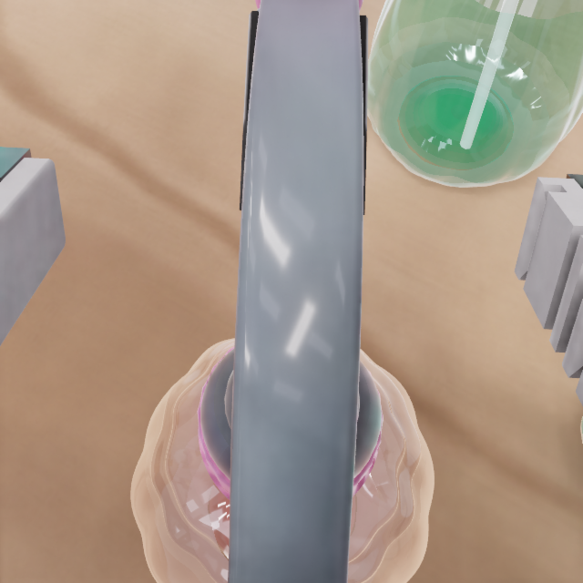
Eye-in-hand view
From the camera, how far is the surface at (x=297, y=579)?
Roughly 3.0 in

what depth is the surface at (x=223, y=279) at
Roughly 10.8 in

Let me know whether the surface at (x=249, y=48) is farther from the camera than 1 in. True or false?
True

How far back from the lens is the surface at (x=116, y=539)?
Roughly 9.2 in

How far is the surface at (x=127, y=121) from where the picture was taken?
Roughly 11.9 in

